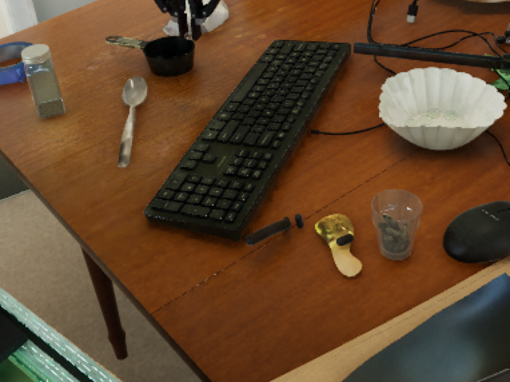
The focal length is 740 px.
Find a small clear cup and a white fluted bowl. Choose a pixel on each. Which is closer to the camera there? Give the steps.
Small clear cup: pixel (410, 213), depth ≈ 80.0 cm
White fluted bowl: pixel (449, 90), depth ≈ 100.3 cm
Depths: 80.0 < 100.3
Closer: small clear cup
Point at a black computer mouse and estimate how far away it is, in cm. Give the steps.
Pixel: (490, 238)
Edges: (475, 207), (475, 262)
Span in the image = 262 − 207 = 55 px
Real span ≈ 6.1 cm
Distance from the camera = focal length × real span ÷ span in the image = 740 × 6.1 ÷ 55 = 82.1 cm
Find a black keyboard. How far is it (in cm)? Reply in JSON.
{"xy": [228, 184], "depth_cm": 91.7}
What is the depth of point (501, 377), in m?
0.109
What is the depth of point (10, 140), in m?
1.109
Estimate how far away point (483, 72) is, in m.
1.079
